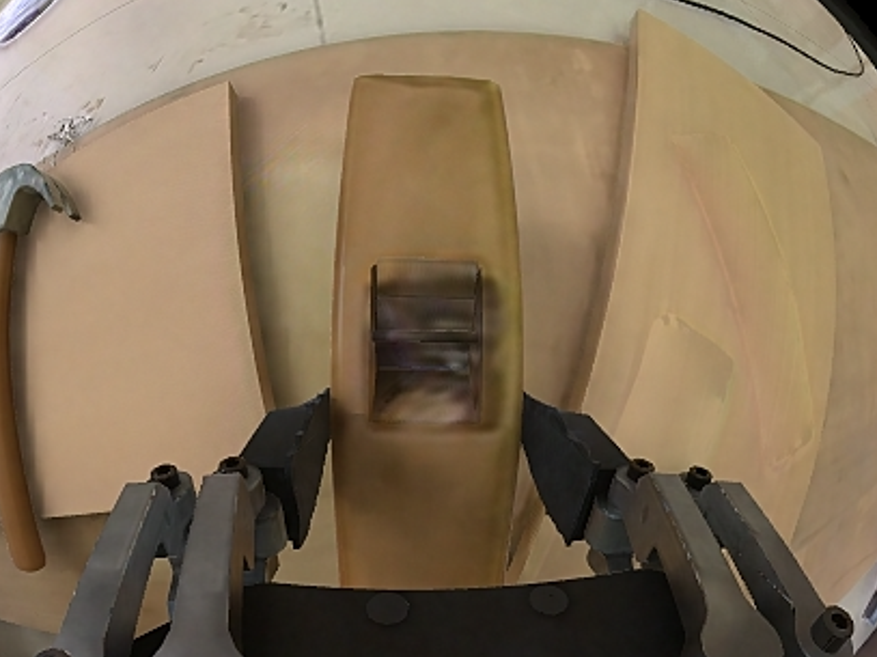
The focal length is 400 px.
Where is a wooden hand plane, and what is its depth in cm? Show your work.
Position in the image: (393, 285)
Opposite edges: (332, 331), (523, 331)
Span in the image = 523 − 332 = 191 px
True span ≈ 5.4 cm
Distance from the camera = focal length × true span / span in the image = 400 × 5.4 / 191 = 11.3 cm
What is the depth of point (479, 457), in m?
0.11
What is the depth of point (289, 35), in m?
0.21
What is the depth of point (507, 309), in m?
0.11
